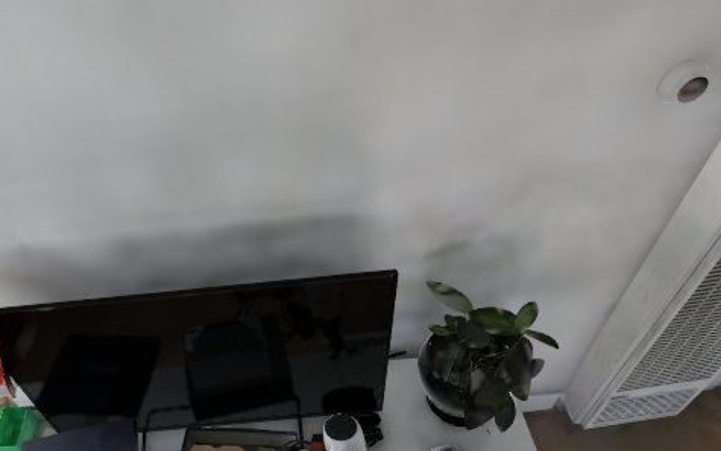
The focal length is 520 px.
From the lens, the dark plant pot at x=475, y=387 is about 1.26 m away.
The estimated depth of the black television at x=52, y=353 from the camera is 1.11 m.
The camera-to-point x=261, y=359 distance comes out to 1.25 m.
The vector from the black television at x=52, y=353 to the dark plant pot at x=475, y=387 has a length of 1.01 m.
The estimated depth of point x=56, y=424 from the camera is 1.30 m.
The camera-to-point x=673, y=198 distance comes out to 1.47 m.
